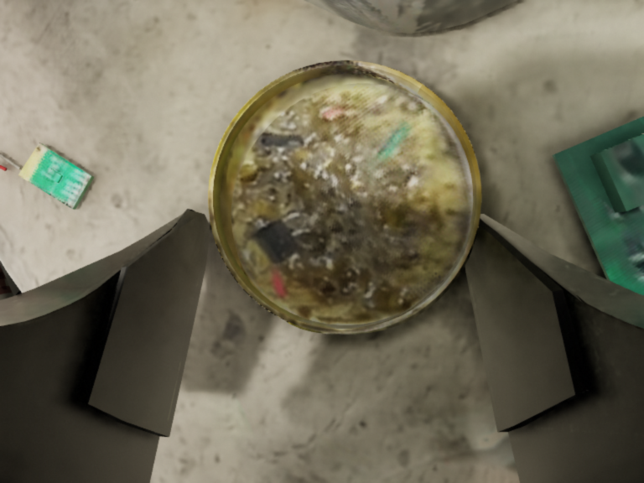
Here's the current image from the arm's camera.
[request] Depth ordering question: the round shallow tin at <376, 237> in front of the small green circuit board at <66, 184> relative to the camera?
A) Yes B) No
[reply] A
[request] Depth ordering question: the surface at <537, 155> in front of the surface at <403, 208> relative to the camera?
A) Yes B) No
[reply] B
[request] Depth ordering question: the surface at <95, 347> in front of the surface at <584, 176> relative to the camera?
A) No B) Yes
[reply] B
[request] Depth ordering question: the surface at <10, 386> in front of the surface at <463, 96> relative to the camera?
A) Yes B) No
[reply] A
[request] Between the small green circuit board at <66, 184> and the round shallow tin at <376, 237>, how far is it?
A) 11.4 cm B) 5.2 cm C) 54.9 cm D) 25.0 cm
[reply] A
